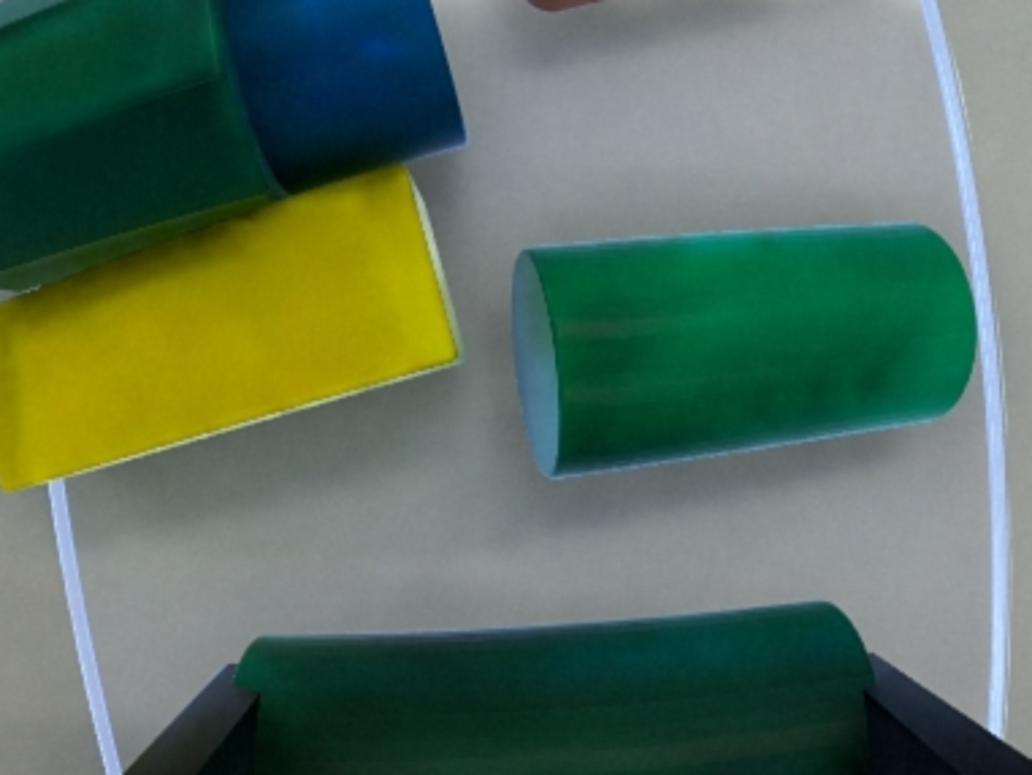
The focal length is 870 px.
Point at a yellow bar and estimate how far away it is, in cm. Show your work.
Position in the image: (196, 364)
Edge pixels: (180, 236), (236, 428)
Size in pixels = √((236 - 180)² + (428 - 236)²) = 200 px
Actual size ≈ 2.5 cm
Depth = focal length · actual size / size in pixels = 870 · 2.5 / 200 = 10.9 cm
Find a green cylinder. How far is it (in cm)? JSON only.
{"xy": [776, 692], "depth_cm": 7.1}
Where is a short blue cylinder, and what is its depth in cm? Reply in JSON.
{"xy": [334, 79], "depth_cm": 9.4}
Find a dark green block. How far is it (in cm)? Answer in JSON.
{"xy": [55, 188], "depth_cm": 9.2}
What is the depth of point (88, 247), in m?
0.10
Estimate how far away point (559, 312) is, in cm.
9.7
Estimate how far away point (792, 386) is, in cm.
10.2
